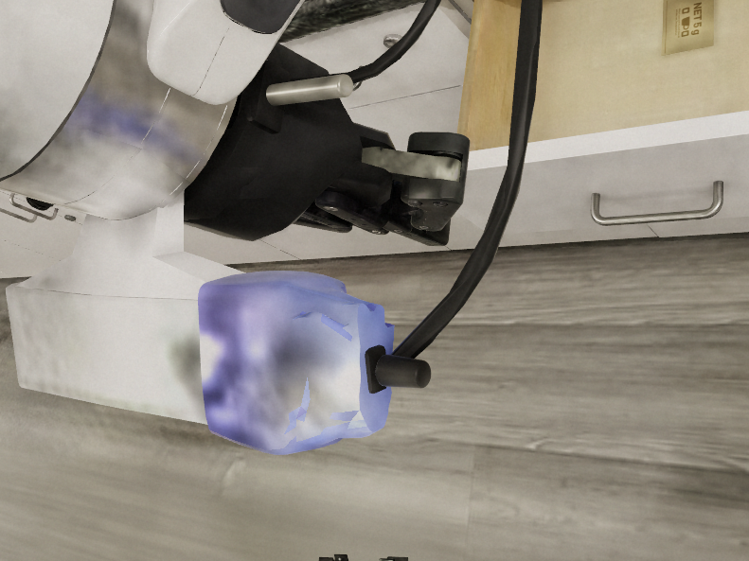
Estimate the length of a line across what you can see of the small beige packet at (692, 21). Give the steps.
Actual size: about 4.6 cm
Opposite edges: (662, 21), (713, 21)
Size in the image = 713 - 662 = 51 px
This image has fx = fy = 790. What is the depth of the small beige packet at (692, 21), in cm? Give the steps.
Depth = focal length * actual size / size in the image = 790 * 4.6 / 51 = 71.3 cm
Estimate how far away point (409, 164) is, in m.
0.299
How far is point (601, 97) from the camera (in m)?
0.759
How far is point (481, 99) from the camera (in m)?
0.766
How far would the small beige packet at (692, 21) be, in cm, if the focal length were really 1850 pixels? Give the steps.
Depth = focal length * actual size / size in the image = 1850 * 4.6 / 51 = 166.9 cm
